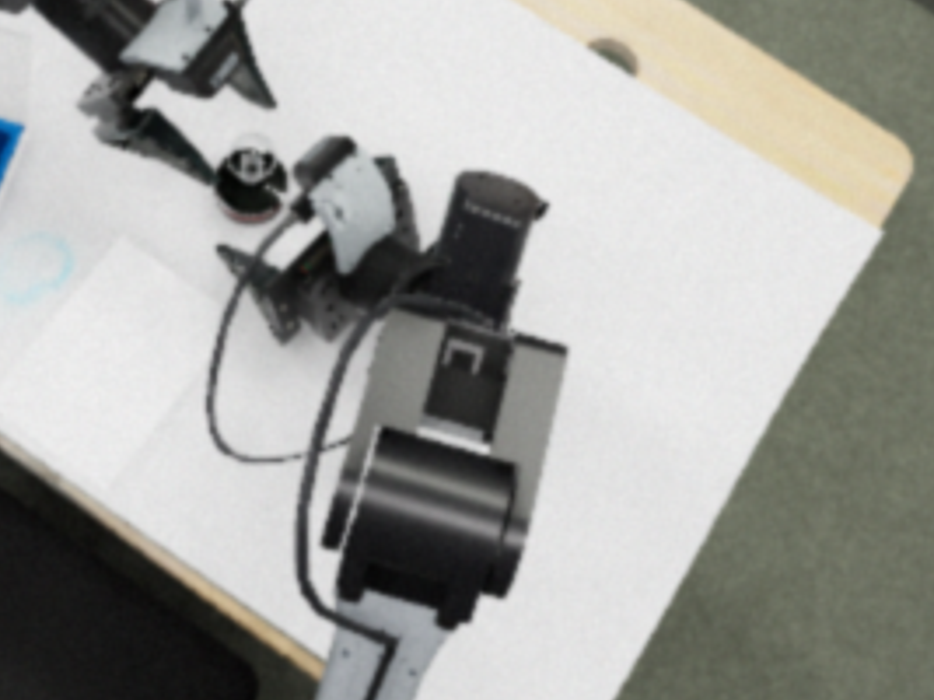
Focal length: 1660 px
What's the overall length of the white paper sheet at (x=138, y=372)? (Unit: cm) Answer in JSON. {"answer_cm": 14.5}
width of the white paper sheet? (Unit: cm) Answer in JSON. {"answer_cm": 10.2}
